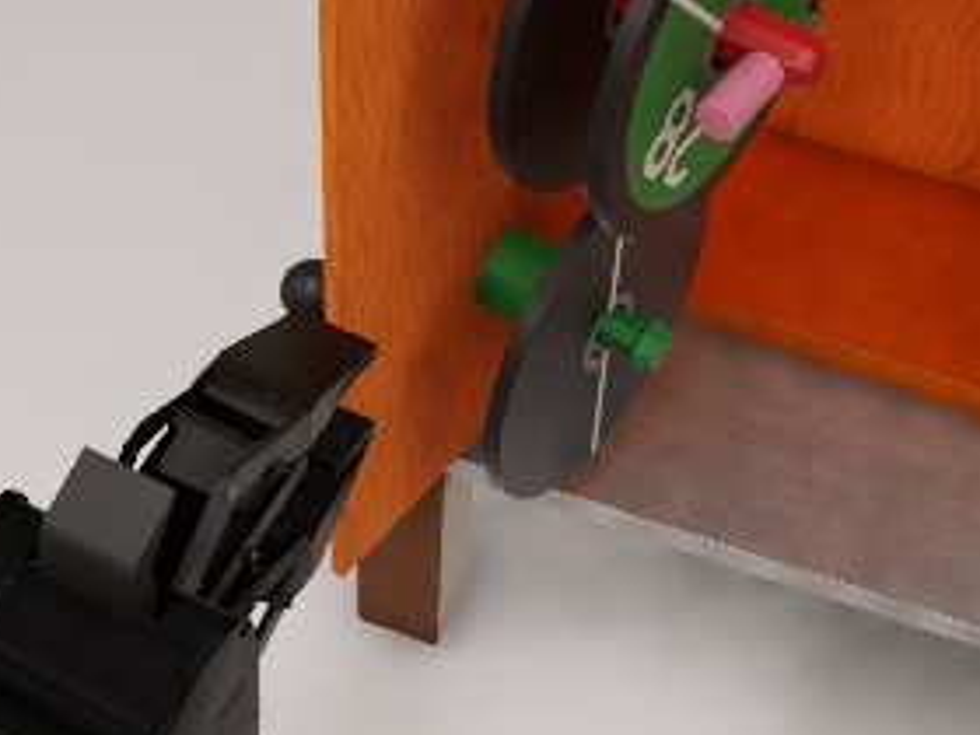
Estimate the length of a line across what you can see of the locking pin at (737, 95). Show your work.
Physical size ~ 3.1 cm
Edge pixels: (703, 130), (774, 59)
Apparent size = sqrt((774 - 703)**2 + (130 - 59)**2) = 100 px
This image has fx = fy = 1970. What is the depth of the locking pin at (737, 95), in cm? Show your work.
Depth = focal length * physical size / apparent size = 1970 * 3.1 / 100 = 61.1 cm
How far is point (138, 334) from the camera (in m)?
1.05
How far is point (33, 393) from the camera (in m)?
1.02
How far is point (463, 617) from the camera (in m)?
0.92
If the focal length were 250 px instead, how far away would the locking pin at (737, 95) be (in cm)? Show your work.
Depth = focal length * physical size / apparent size = 250 * 3.1 / 100 = 7.8 cm
